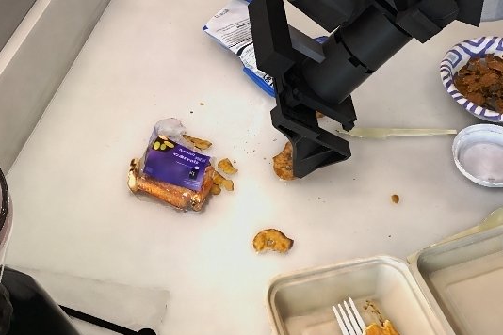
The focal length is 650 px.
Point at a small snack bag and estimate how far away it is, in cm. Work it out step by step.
Pixel: (183, 179)
Opposite edges: (142, 155), (213, 173)
Size in pixels = √((213 - 142)² + (173 - 155)²) = 73 px
Actual size ≈ 8.2 cm
Distance from the camera = focal length · actual size / size in pixels = 650 · 8.2 / 73 = 73.0 cm
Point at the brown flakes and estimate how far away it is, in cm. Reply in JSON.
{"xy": [485, 71], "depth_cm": 85.2}
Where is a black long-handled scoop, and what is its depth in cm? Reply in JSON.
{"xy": [148, 334], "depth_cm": 64.6}
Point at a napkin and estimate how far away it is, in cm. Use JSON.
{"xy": [105, 296], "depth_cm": 67.2}
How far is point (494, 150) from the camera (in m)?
0.795
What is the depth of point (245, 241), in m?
0.716
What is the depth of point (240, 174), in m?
0.769
